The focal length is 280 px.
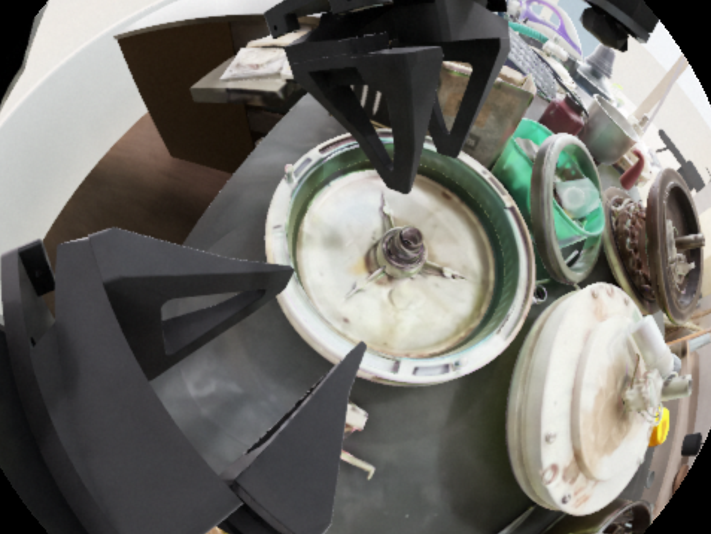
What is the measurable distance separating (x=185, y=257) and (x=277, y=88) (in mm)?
591

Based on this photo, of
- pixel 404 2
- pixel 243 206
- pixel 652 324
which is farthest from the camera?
pixel 243 206

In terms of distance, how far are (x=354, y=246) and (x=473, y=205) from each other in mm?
117

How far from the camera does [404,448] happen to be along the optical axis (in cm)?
17.0

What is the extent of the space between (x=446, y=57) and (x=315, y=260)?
161 mm

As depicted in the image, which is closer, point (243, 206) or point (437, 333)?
point (437, 333)

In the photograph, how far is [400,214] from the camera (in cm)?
23.6

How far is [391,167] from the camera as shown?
0.420 feet

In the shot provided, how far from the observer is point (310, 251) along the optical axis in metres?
0.205

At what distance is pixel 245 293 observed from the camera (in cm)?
10.6

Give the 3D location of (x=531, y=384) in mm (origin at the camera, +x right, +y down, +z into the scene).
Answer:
(120, 79, 148)

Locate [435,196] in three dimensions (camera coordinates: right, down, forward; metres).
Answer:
(0.075, -0.065, 0.241)

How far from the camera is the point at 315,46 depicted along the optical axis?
0.079m

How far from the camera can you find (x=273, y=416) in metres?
0.169

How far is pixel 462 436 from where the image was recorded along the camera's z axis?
0.577 ft

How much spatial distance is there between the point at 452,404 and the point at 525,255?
0.128 metres

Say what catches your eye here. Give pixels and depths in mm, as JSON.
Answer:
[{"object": "papers", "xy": [230, 76], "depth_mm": 495}, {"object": "translucent packet", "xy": [577, 199], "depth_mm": 212}, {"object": "steel mug", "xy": [604, 127], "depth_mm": 261}, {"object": "white fan motor", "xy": [583, 373], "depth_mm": 131}, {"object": "grey metal ring", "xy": [546, 164], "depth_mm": 189}, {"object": "thin grey metal strip", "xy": [500, 533], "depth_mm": 133}]

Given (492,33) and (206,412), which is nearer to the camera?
(492,33)
